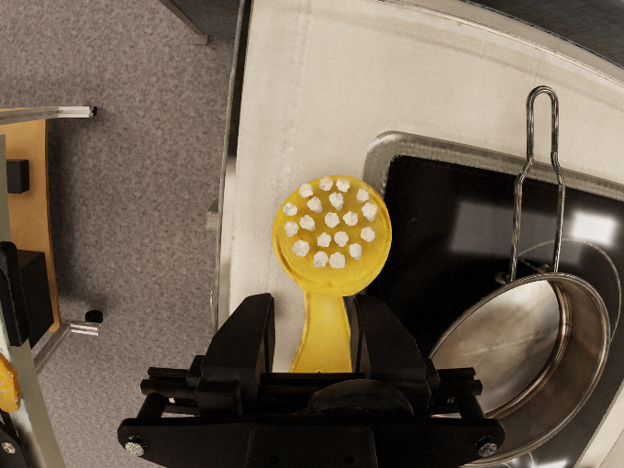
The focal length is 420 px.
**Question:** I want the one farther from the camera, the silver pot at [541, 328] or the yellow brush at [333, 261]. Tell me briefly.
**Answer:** I think the silver pot.

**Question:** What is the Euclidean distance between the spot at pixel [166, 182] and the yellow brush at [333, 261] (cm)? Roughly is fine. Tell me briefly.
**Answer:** About 71 cm, straight-line.

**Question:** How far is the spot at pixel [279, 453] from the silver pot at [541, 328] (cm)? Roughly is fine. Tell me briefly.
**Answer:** ~15 cm

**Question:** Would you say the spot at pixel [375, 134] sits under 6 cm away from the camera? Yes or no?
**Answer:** no

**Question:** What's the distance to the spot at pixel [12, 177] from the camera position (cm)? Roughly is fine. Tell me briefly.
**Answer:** Around 61 cm.

